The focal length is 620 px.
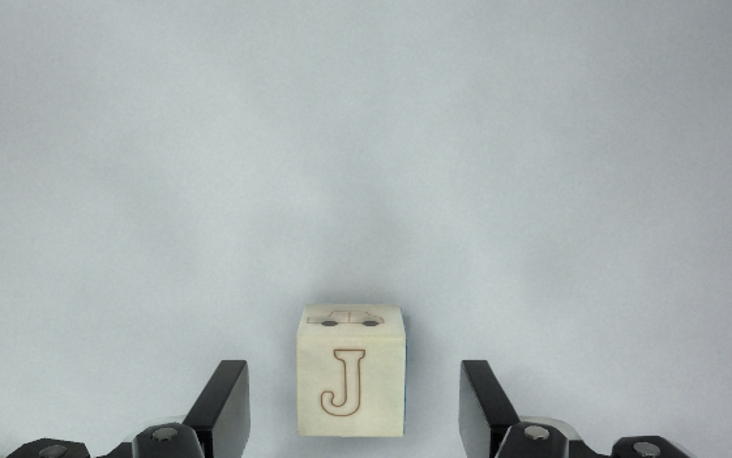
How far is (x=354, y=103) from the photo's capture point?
183mm

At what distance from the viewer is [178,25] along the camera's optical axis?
0.179 m

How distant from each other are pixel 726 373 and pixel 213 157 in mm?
175

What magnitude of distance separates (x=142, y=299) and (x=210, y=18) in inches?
3.42

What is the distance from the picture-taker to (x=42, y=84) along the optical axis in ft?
0.596

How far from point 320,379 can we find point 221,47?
0.322ft

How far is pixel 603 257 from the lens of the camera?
19.2 centimetres

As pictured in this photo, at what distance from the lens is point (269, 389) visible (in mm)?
199

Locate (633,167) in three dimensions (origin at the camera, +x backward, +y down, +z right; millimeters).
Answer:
(-187, -18, 80)

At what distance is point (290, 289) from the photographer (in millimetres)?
193

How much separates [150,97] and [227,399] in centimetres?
9.4

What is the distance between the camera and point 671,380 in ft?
0.655

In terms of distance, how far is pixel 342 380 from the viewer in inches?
6.57

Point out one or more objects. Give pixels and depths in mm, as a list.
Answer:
- wooden letter cube (362, 338): 165 mm

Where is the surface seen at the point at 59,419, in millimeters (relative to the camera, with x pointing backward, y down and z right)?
(-201, 62, -99)

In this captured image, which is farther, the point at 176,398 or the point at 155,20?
the point at 176,398
